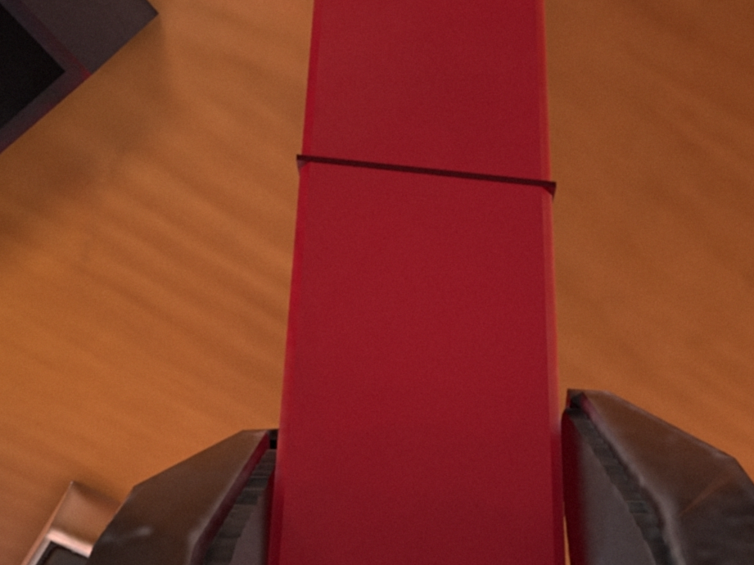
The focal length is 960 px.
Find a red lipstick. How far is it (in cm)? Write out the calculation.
Pixel: (457, 51)
Endpoints: (313, 0), (544, 6)
Apparent size = √((544 - 313)² + (6 - 0)²) = 231 px
Real size ≈ 2.2 cm
Distance from the camera = focal length × real size / apparent size = 960 × 2.2 / 231 = 9.1 cm
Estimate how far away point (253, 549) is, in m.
0.065
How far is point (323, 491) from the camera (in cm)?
7.1
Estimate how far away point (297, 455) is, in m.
0.072
